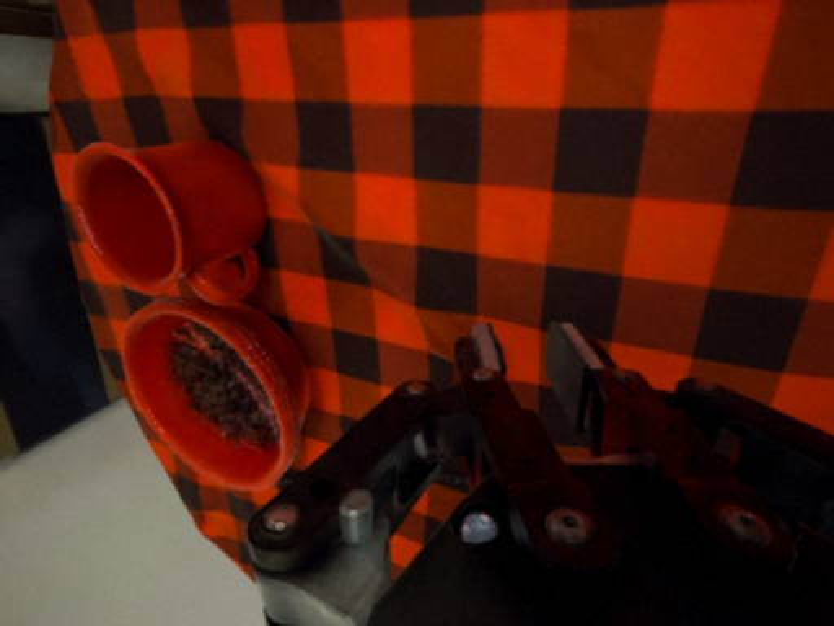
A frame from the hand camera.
- Determine how far the end effector tips are from the red bowl at pixel (160,320). Answer in millimetres. Return JSON.
- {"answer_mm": 299}
- How far in front of the tool tip does the red mug at pixel (140,196) sit along the gripper's pointing direction, ignoring sideways offset in millimetres? Return JSON.
- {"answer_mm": 174}
- Give the depth of point (673,2) relative to the camera. Answer in millimetres. Return JSON.
- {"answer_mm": 194}
- Does the TCP fall short of point (660,36) after 60 millimeters along its heading? Return JSON.
- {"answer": true}
- Say how the jaws should travel, in their own frame, to arrive at point (341,52). Answer in millimetres. Return JSON. Use signs: + is right and down and forward.
- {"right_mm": -84, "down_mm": -115, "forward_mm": 145}
- which way to nudge the arm for the red mug at pixel (140,196), left or right
Return JSON.
- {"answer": "left"}
